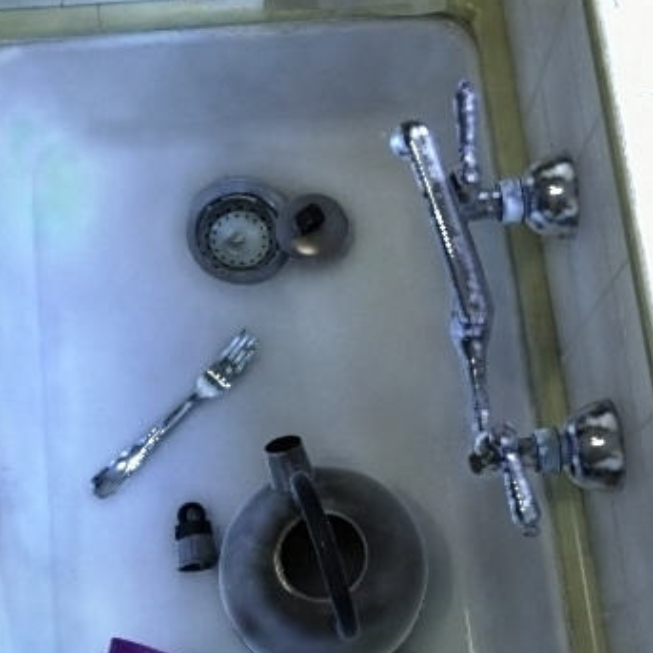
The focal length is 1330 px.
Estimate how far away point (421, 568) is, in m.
1.18
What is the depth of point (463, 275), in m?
0.98
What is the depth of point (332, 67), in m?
1.30
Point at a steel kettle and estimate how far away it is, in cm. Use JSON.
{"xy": [339, 577], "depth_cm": 103.2}
